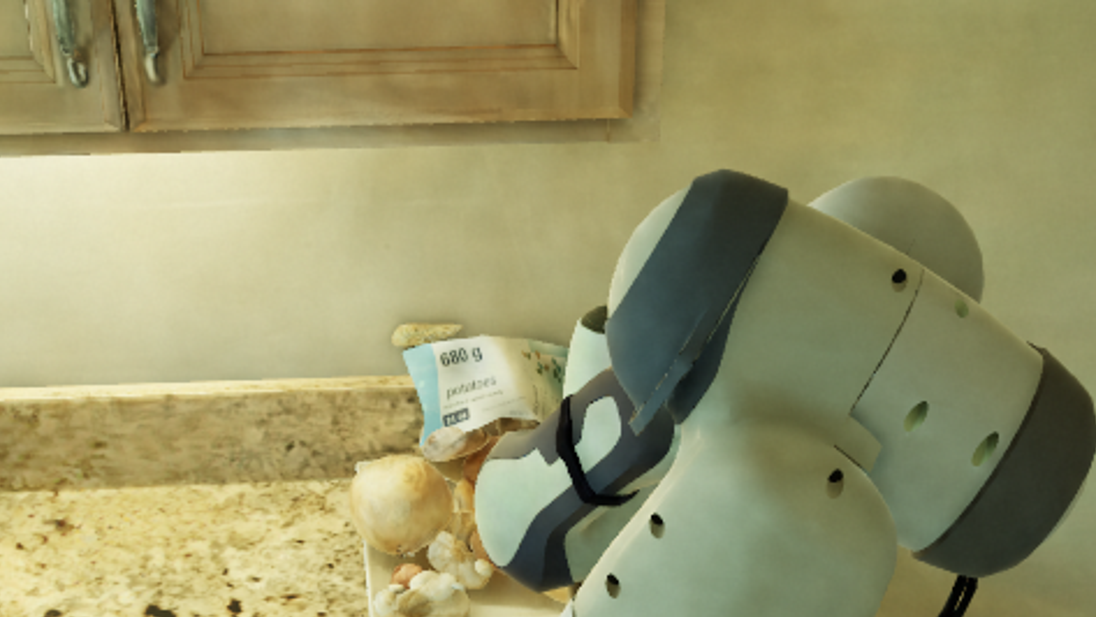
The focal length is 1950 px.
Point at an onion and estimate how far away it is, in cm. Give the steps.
Pixel: (388, 511)
Edges: (363, 539), (435, 467)
Apparent size = √((435 - 363)² + (539 - 467)²) = 102 px
True size ≈ 9.0 cm
Depth = focal length × true size / apparent size = 1950 × 9.0 / 102 = 172.1 cm
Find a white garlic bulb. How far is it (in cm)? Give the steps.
Pixel: (443, 590)
Edges: (373, 603), (467, 594)
Apparent size = √((467 - 373)² + (603 - 594)²) = 94 px
True size ≈ 8.5 cm
Depth = focal length × true size / apparent size = 1950 × 8.5 / 94 = 176.3 cm
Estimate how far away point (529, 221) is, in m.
1.784
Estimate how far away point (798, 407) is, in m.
0.779
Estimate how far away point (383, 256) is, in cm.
179.2
